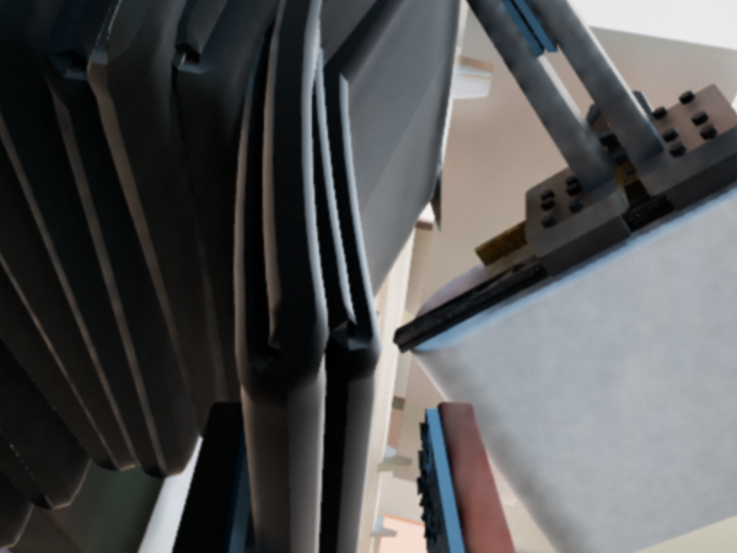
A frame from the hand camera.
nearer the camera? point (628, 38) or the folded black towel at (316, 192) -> folded black towel at (316, 192)
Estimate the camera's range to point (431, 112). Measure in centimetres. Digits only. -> 22.0
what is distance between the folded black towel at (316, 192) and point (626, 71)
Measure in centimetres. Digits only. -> 91.8
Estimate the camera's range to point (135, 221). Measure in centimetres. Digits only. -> 13.0
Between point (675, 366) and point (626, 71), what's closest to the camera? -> point (675, 366)
